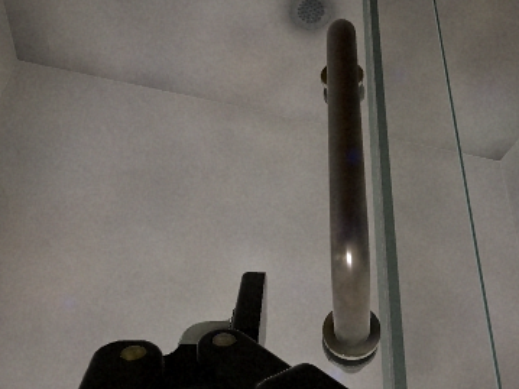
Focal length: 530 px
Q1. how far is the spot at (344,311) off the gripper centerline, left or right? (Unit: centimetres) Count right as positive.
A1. -1.1

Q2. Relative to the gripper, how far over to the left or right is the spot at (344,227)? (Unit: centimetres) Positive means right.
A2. -1.2

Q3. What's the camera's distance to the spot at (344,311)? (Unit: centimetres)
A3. 25.4

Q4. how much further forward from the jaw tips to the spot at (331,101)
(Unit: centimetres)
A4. 15.2

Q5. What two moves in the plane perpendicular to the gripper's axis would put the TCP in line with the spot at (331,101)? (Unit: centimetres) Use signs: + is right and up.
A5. (-1.5, 4.2)

